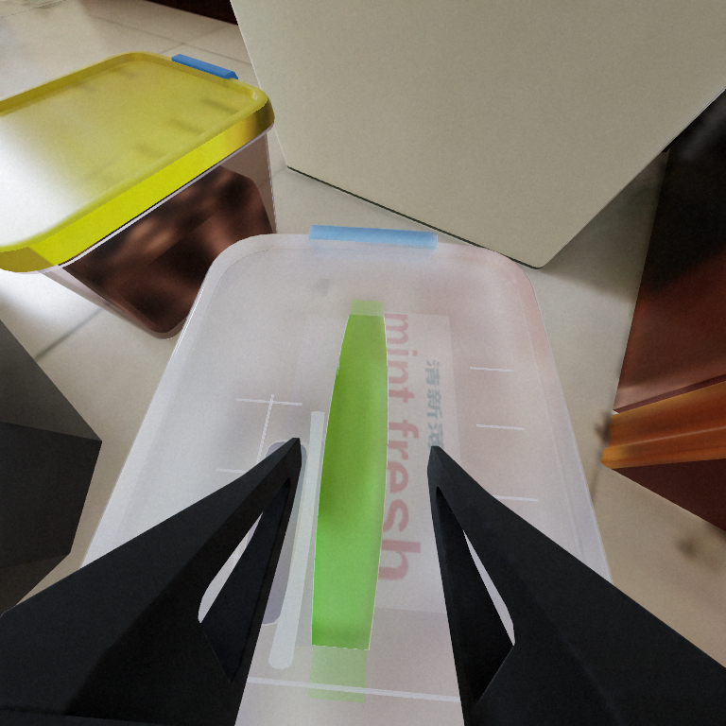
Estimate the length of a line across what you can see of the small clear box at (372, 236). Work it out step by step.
Physical size ~ 8.2 cm
Edges: (309, 233), (437, 240)
Size in pixels = sqrt((437 - 309)**2 + (240 - 233)**2) = 128 px
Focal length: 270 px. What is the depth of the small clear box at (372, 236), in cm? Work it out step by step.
Depth = focal length * physical size / size in pixels = 270 * 8.2 / 128 = 17.3 cm
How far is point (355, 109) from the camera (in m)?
0.342
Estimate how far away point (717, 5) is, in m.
0.172
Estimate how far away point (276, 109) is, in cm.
40.5
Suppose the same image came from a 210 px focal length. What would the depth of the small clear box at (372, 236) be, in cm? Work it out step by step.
Depth = focal length * physical size / size in pixels = 210 * 8.2 / 128 = 13.5 cm
